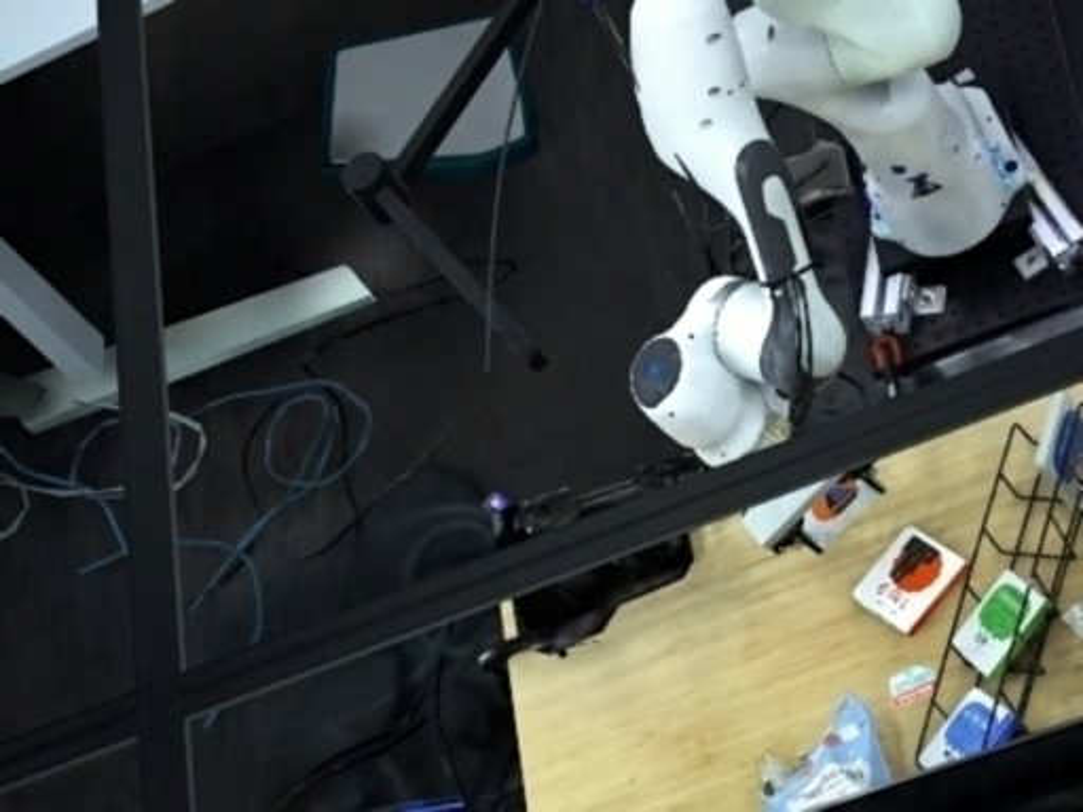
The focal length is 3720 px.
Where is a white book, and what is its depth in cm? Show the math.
Location: (908, 569)
Edge pixels: (880, 617), (939, 545)
Size in the image = √((939 − 880)² + (617 − 545)²) = 93 px
Actual size ≈ 10.0 cm
Depth = focal length × actual size / size in the image = 3720 × 10.0 / 93 = 400.0 cm
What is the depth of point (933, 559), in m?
3.957
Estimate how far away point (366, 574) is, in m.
5.342
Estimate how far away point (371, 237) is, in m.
5.685
